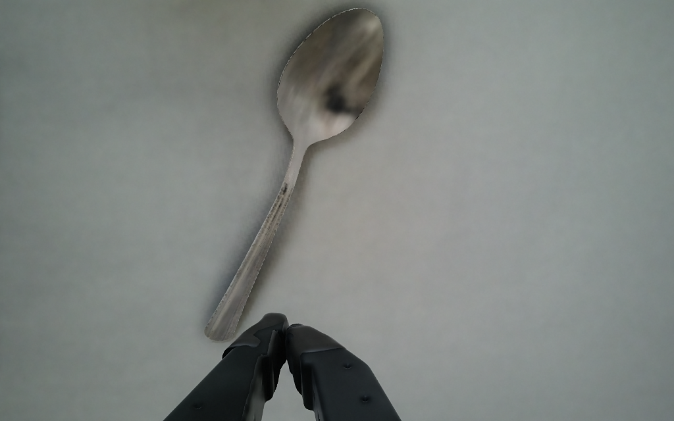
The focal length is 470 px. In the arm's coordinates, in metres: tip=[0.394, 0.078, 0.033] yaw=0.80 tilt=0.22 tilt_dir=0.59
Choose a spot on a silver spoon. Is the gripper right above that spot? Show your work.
Silver spoon: at (317, 87)
Spot straight below the gripper: (299, 206)
Gap right in the image ≈ 0.008 m
Gap up in the image ≈ 0.047 m
Image right, in the arm's axes = (cos(yaw), sin(yaw)) = (cos(0.80), sin(0.80)) = (0.697, 0.717)
Image up, in the arm's axes = (-sin(yaw), cos(yaw)) = (-0.717, 0.697)
Move = gap right × image right + gap up × image up = 0.008 × (0.697, 0.717) + 0.047 × (-0.717, 0.697) = (-0.028, 0.038) m
Target = tip + move = (0.394, 0.078) + (-0.028, 0.038) = (0.366, 0.116) m
Distance to move = √((-0.028)² + 0.038²) = 0.047 m
Lined up (within 0.02 m)? 0.047 ≥ 0.02, so no
